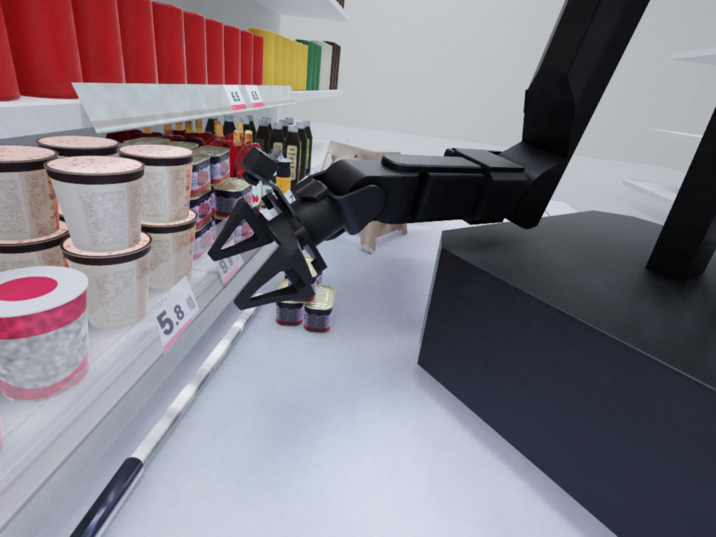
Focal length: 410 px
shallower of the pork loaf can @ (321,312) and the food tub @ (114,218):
the food tub
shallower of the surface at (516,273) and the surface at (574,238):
the surface at (516,273)
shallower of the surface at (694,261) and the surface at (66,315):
the surface at (66,315)
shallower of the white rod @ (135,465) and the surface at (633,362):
the surface at (633,362)
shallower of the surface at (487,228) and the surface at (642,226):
the surface at (487,228)
